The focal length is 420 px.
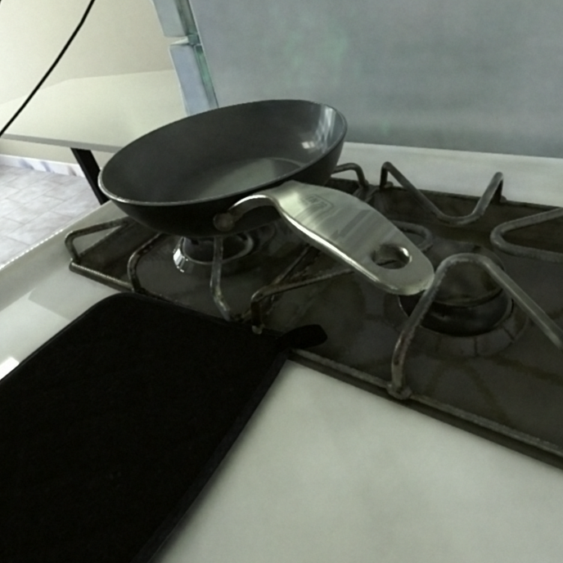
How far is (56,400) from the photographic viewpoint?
0.882 ft

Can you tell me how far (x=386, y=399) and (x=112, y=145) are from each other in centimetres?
117.6

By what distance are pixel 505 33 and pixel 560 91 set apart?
7.1 centimetres

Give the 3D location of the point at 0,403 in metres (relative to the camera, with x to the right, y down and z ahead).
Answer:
(-0.179, 0.078, 0.277)

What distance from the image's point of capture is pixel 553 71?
355mm

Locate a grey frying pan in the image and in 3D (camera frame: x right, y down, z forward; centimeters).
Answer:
[232, 158], at (-4.9, -12.9, 43.4)

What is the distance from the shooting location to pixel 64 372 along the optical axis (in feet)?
0.941

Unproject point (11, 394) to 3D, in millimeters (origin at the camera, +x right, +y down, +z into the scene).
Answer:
(-175, 73, 281)

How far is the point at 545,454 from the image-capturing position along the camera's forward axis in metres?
0.187

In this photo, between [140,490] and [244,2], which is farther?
[244,2]

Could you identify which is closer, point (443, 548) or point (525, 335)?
point (443, 548)

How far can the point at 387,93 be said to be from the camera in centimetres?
45.2

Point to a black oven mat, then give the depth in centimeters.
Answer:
(28, 508), 21.5 centimeters

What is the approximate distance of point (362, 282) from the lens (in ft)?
1.097

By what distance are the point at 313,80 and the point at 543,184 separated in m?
0.285

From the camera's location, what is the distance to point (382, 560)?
0.172 meters

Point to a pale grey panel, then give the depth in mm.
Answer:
[175, 17], 553 mm

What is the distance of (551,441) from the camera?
0.211 meters

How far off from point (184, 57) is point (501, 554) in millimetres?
638

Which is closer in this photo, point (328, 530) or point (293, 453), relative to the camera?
point (328, 530)
